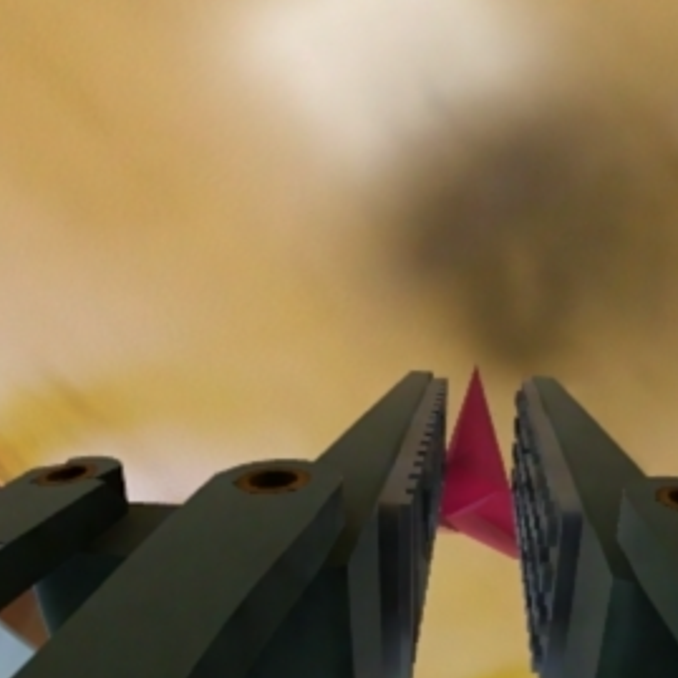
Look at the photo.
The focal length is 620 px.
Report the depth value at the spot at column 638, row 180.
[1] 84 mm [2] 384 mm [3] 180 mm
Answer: 3
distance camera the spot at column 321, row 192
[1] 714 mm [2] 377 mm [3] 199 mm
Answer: 3
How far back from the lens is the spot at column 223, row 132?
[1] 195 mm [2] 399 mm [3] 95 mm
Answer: 1
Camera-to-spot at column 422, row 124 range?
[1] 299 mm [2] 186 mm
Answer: 2
